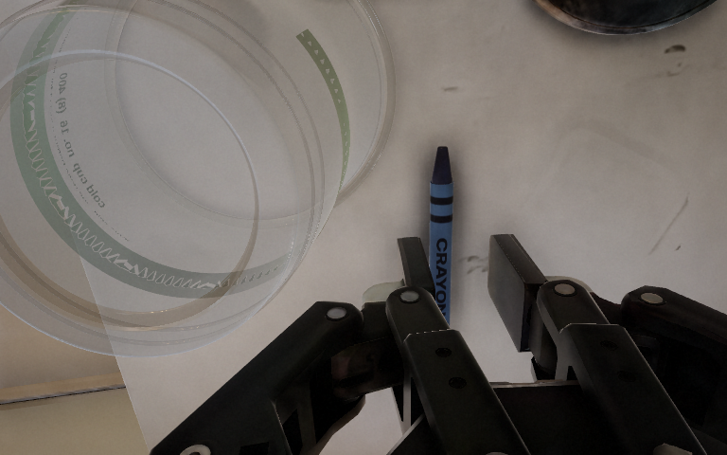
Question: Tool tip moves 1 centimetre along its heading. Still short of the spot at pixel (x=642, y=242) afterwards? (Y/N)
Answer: Y.

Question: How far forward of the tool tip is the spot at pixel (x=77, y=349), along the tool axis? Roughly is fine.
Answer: Approx. 23 centimetres.

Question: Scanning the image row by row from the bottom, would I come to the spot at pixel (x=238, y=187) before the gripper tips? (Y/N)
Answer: N.

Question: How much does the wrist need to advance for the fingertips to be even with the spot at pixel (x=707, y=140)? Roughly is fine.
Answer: Approx. 2 centimetres.

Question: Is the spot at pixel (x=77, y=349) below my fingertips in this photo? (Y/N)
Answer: Y.

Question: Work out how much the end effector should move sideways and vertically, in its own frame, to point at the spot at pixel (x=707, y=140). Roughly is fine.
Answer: Right 9 centimetres; up 4 centimetres.

